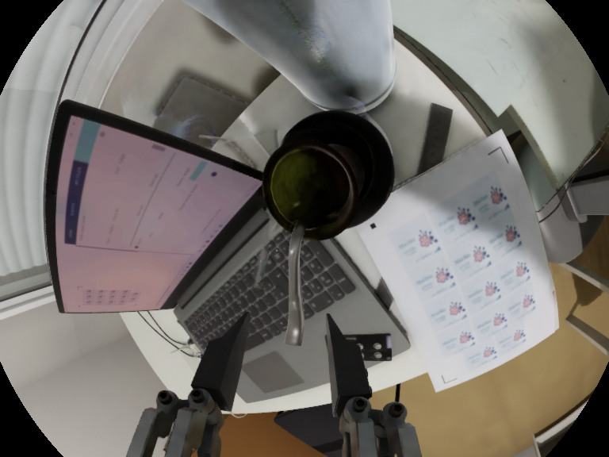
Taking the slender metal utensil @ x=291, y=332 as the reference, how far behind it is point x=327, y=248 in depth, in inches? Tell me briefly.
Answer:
Just about 4.5 inches.
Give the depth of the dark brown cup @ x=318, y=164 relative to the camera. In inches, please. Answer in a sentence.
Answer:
The depth is 6.2 inches.
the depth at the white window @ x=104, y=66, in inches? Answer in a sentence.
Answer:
I'd estimate 5.5 inches.
